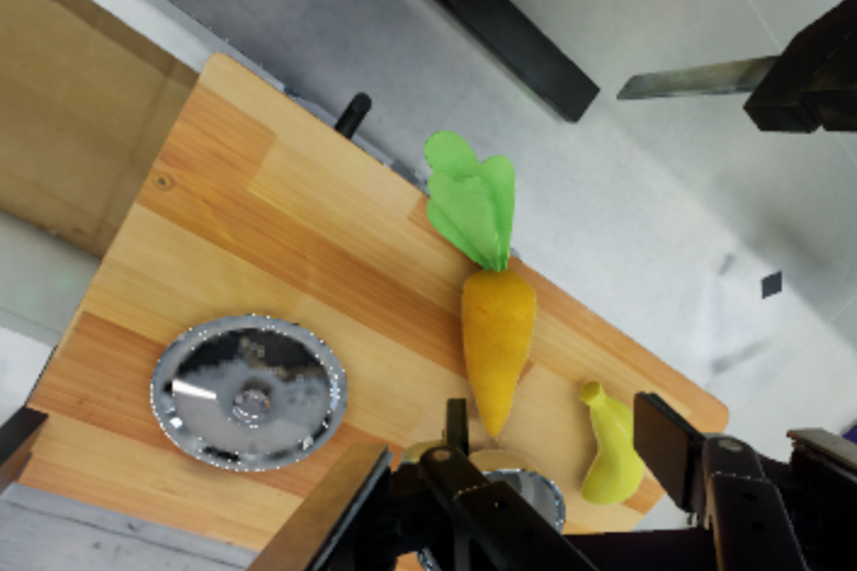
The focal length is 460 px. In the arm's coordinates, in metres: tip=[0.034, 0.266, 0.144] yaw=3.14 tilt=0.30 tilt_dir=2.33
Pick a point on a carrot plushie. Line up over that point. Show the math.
Carrot plushie: at (474, 193)
Going straight down, the gripper lands at: (494, 332)
Gap right in the image ~ -0.004 m
Gap up in the image ~ 0.065 m
Image right, in the arm's axes = (cos(yaw), sin(yaw)) = (cos(3.14), sin(3.14)) = (-1.000, 0.002)
Image up, in the arm's axes = (-sin(yaw), cos(yaw)) = (-0.002, -1.000)
Move = gap right * image right + gap up * image up = -0.004 * (-1.000, 0.002) + 0.065 * (-0.002, -1.000) = (0.004, -0.065) m
Target = tip + move = (0.034, 0.266) + (0.004, -0.065) = (0.038, 0.201) m
Length of the move = sqrt(0.004**2 + (-0.065)**2) = 0.065 m
Already lined up (within 0.02 m)? 0.065 >= 0.02, so no
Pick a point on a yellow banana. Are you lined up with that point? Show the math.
Yellow banana: at (608, 475)
Going straight down, the gripper lands at: (494, 332)
Gap right in the image ~ 0.081 m
Gap up in the image ~ -0.122 m
Image right, in the arm's axes = (cos(yaw), sin(yaw)) = (cos(3.14), sin(3.14)) = (-1.000, 0.002)
Image up, in the arm's axes = (-sin(yaw), cos(yaw)) = (-0.002, -1.000)
Move = gap right * image right + gap up * image up = 0.081 * (-1.000, 0.002) + (-0.122) * (-0.002, -1.000) = (-0.081, 0.122) m
Target = tip + move = (0.034, 0.266) + (-0.081, 0.122) = (-0.047, 0.388) m
Length of the move = sqrt((-0.081)**2 + 0.122**2) = 0.146 m
Lined up (within 0.02 m)? 0.146 >= 0.02, so no
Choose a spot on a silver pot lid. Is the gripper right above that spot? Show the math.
Silver pot lid: at (280, 419)
Going straight down, the gripper lands at: (494, 332)
Gap right in the image ~ -0.115 m
Gap up in the image ~ -0.054 m
Image right, in the arm's axes = (cos(yaw), sin(yaw)) = (cos(3.14), sin(3.14)) = (-1.000, 0.002)
Image up, in the arm's axes = (-sin(yaw), cos(yaw)) = (-0.002, -1.000)
Move = gap right * image right + gap up * image up = -0.115 * (-1.000, 0.002) + (-0.054) * (-0.002, -1.000) = (0.115, 0.054) m
Target = tip + move = (0.034, 0.266) + (0.115, 0.054) = (0.149, 0.320) m
Length of the move = sqrt(0.115**2 + 0.054**2) = 0.127 m
Lined up (within 0.02 m)? 0.127 >= 0.02, so no
